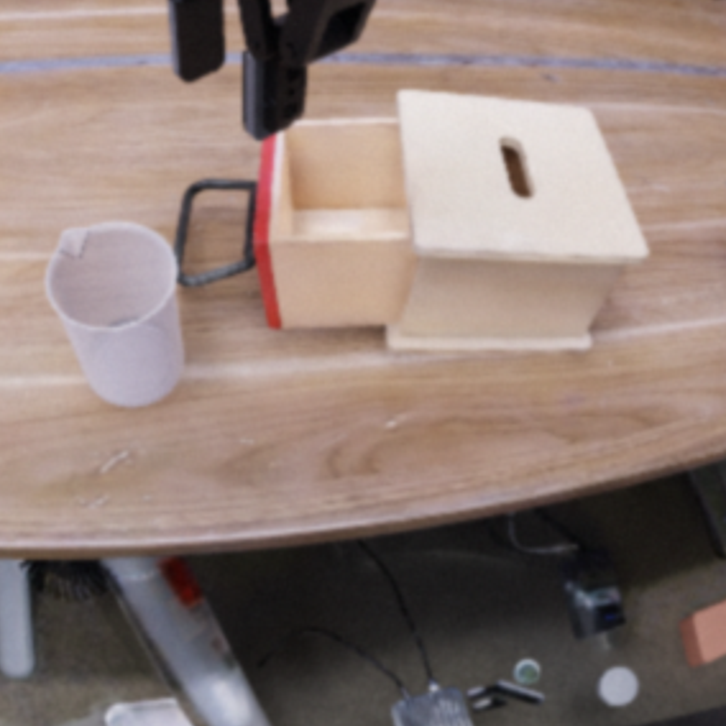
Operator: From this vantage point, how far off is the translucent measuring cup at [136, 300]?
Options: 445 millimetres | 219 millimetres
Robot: 445 millimetres
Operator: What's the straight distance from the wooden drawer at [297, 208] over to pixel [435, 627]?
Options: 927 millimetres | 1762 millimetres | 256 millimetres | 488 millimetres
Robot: 927 millimetres
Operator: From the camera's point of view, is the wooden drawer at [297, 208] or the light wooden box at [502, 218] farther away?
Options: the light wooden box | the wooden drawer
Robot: the wooden drawer
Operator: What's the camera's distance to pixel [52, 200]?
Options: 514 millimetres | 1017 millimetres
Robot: 514 millimetres
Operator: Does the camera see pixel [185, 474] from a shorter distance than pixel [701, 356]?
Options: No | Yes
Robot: Yes
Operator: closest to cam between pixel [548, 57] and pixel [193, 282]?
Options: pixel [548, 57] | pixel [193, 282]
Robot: pixel [193, 282]
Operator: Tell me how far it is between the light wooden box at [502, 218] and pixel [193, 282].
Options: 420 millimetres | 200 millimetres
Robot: 200 millimetres
